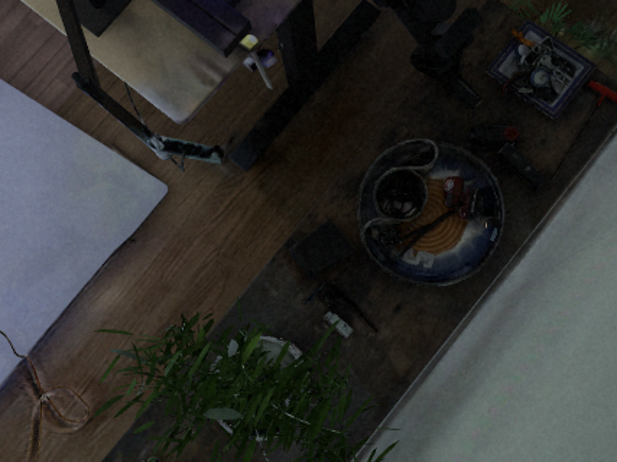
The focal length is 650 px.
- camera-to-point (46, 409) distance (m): 2.0
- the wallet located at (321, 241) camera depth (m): 1.2
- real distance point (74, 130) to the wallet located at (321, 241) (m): 1.2
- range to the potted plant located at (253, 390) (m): 0.9
